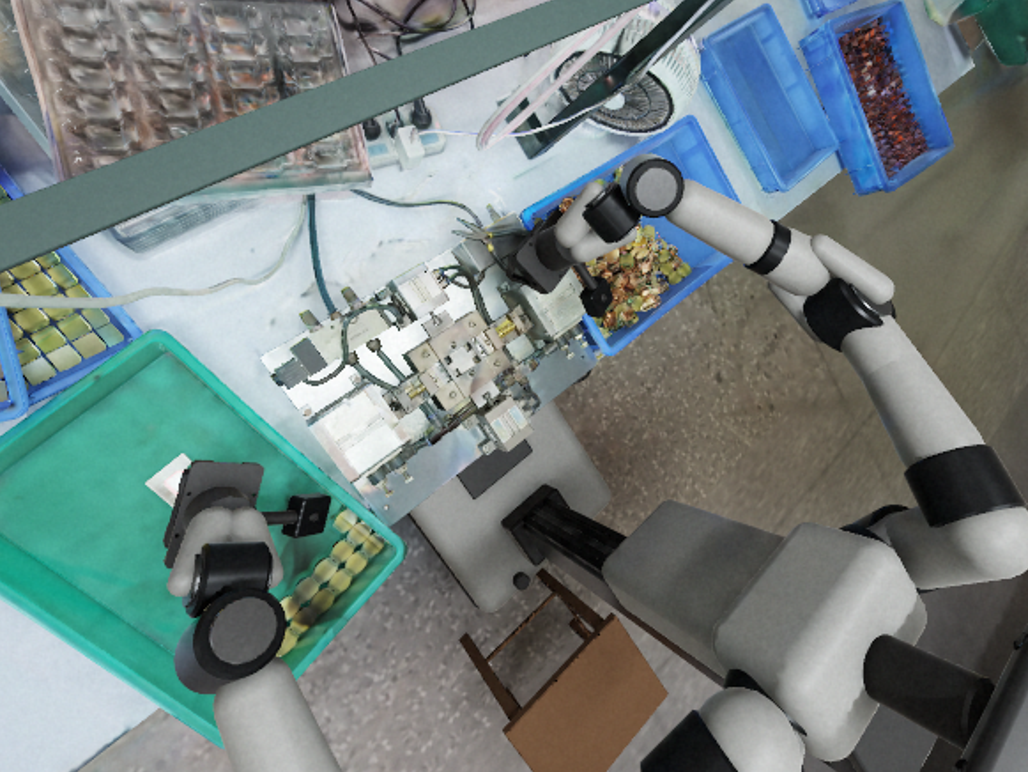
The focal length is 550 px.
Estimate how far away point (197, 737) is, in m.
1.275
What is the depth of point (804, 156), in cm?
132.9
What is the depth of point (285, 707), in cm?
41.6
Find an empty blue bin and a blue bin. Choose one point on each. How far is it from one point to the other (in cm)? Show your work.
Empty blue bin: pixel (763, 108), depth ≈ 127.9 cm
Blue bin: pixel (843, 123), depth ≈ 135.9 cm
Difference in the image plane ≈ 22.2 cm
Depth difference = 135.9 - 127.9 = 8.0 cm
Distance = √(difference in the image plane² + depth difference²) = √(22.2² + 8.0²) = 23.6 cm
